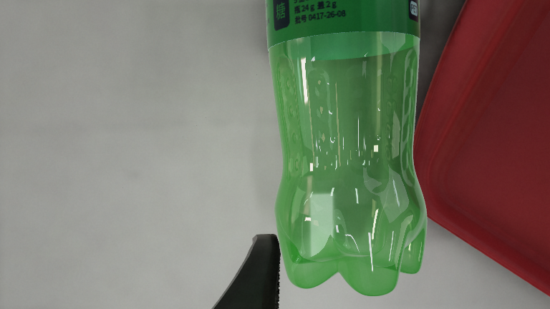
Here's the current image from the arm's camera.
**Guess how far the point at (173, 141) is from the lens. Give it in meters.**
0.208 m

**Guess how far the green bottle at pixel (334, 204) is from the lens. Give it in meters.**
0.156 m

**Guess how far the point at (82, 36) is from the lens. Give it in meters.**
0.200 m

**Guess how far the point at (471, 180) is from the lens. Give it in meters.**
0.222 m

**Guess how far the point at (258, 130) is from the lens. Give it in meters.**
0.212 m

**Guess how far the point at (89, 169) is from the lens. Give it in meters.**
0.205 m

